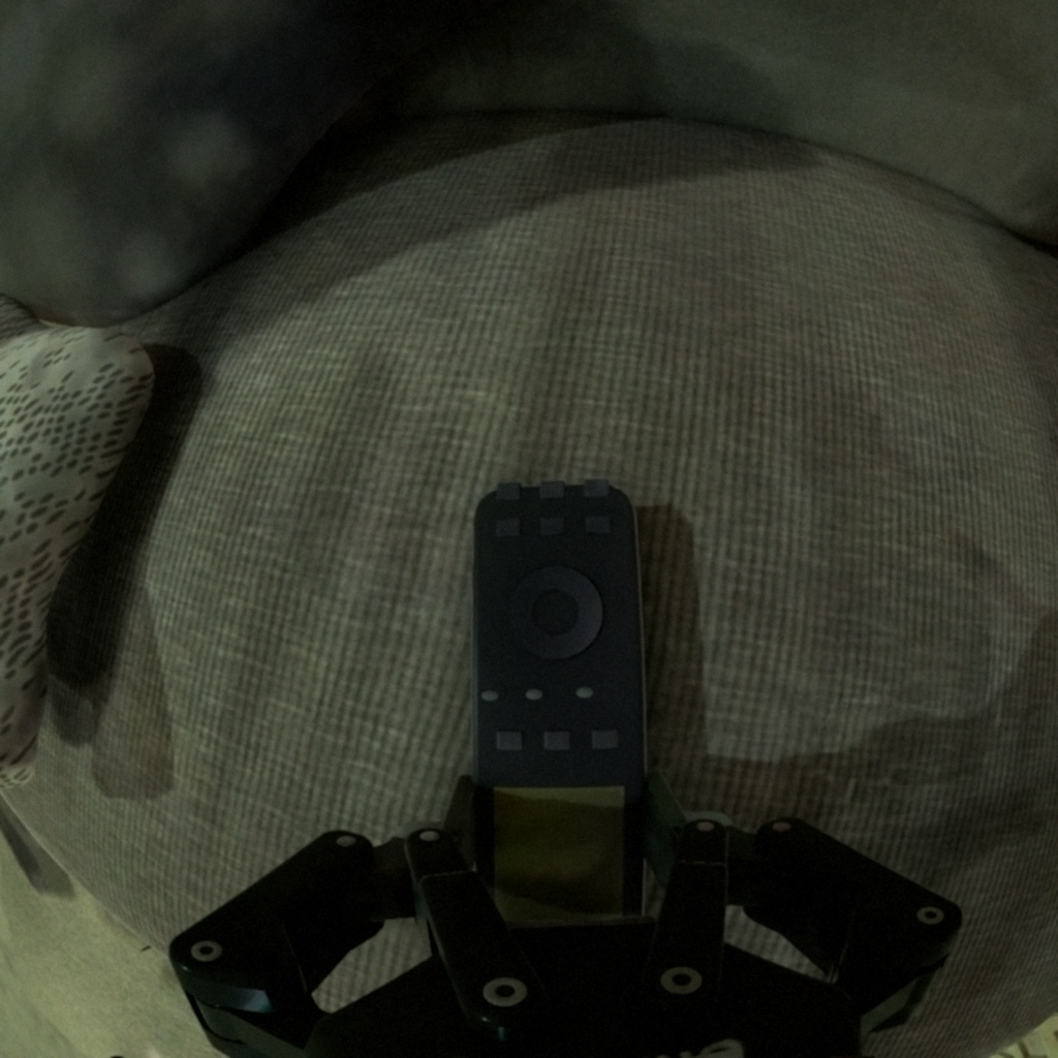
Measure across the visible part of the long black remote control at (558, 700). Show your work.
Physical size ≈ 5.2 cm
Edges: (471, 702), (645, 699)
Size in pixels = √((645 - 471)² + (702 - 699)²) = 174 px
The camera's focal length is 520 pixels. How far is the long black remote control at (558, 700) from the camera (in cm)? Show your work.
Distance = focal length · physical size / size in pixels = 520 · 5.2 / 174 = 15.5 cm
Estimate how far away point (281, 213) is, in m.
0.281
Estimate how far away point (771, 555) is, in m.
0.185
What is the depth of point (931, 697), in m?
0.160
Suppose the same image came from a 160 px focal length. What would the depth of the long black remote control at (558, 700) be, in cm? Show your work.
Distance = focal length · physical size / size in pixels = 160 · 5.2 / 174 = 4.8 cm
